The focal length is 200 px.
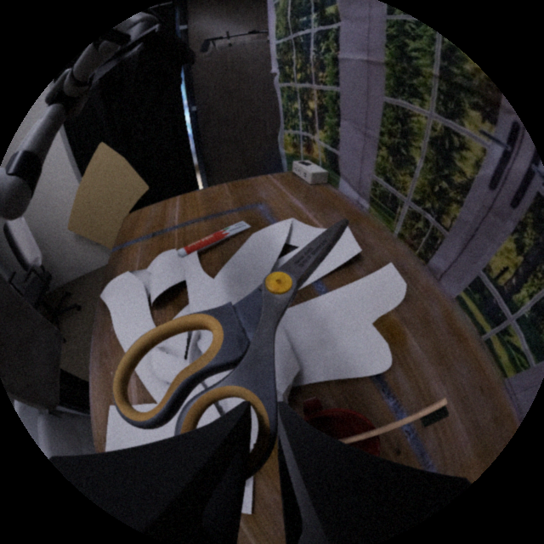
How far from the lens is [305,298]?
0.334 meters

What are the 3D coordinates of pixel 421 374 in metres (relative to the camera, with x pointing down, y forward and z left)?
(0.160, 0.224, -0.233)

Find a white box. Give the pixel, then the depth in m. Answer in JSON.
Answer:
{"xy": [310, 175], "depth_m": 0.599}

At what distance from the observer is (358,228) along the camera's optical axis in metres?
0.462

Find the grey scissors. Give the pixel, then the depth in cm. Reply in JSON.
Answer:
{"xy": [239, 351], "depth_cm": 8.3}

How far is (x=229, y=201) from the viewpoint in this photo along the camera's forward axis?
0.566 metres

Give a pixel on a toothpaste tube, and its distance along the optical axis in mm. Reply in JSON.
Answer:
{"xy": [228, 231], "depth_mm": 447}

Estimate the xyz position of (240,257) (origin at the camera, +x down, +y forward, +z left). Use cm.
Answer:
(-2.8, 38.1, 6.1)

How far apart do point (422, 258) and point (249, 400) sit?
485 mm

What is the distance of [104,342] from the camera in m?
0.272

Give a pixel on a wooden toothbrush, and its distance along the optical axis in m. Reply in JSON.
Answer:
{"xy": [439, 411], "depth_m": 0.090}

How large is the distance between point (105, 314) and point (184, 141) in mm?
1643

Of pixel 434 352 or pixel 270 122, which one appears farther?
pixel 270 122

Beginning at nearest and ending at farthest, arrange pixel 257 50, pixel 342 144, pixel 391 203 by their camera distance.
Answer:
pixel 391 203
pixel 342 144
pixel 257 50

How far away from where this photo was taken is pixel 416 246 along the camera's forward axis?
0.385m

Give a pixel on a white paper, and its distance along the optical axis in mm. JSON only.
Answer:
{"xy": [324, 332], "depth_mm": 285}

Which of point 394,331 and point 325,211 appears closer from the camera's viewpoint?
point 394,331

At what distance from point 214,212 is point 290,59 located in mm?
632

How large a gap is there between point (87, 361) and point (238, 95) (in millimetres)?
2396

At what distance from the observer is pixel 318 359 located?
259mm

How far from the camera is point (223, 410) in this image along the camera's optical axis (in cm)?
21.4

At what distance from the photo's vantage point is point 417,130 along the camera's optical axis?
0.779 ft
